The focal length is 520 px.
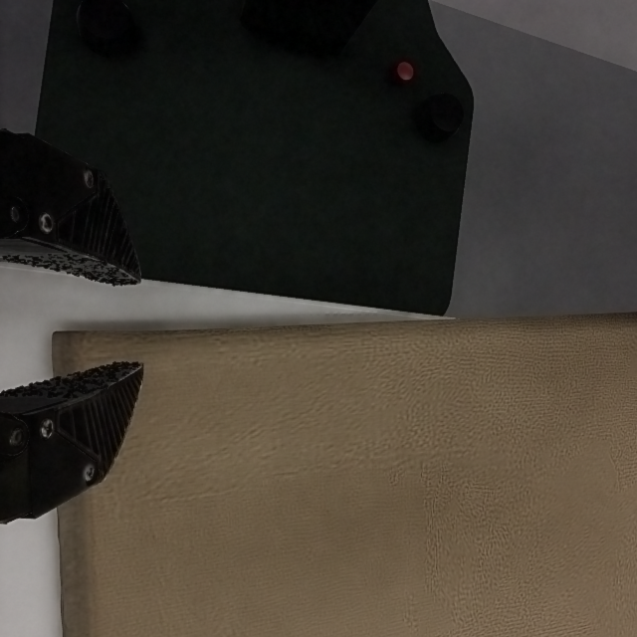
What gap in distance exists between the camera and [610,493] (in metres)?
0.308

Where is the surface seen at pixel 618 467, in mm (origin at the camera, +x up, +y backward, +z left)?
(-88, -310, -178)

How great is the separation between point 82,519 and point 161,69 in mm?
626

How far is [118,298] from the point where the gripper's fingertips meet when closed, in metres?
0.034

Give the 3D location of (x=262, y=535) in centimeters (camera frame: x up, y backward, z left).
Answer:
(-10.2, -24.4, 2.6)

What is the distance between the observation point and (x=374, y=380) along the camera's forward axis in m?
0.259

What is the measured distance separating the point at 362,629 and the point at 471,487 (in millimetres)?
90

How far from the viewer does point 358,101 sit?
765mm

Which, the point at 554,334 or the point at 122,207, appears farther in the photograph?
the point at 122,207

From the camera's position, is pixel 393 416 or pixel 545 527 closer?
pixel 393 416

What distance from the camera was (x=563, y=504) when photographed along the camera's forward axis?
29.7 centimetres

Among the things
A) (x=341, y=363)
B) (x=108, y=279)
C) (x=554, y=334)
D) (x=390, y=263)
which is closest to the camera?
(x=108, y=279)

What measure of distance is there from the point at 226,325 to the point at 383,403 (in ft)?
0.286

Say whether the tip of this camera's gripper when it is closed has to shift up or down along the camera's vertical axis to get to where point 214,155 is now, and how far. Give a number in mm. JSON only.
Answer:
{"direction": "up", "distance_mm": 221}

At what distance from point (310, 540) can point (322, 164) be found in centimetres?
59.6

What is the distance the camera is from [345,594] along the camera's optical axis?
257 mm

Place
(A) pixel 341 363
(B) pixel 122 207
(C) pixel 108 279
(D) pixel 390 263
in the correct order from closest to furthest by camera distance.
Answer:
(C) pixel 108 279, (A) pixel 341 363, (B) pixel 122 207, (D) pixel 390 263

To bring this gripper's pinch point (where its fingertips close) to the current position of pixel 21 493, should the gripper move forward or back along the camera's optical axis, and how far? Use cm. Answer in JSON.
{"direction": "back", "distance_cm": 8.2}

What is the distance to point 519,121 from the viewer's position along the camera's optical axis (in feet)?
4.049

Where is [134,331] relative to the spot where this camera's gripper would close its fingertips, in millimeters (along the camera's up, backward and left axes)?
(-4, -25, 7)

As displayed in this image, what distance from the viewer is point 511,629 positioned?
11.29 inches

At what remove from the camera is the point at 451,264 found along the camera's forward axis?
0.813 m

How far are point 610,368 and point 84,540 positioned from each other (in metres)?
0.290

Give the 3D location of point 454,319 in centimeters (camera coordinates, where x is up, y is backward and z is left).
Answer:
(-0.1, -27.3, -7.1)

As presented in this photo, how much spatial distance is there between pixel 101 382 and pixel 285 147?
2.052 feet

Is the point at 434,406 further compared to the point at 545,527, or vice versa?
the point at 545,527

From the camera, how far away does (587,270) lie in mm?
1304
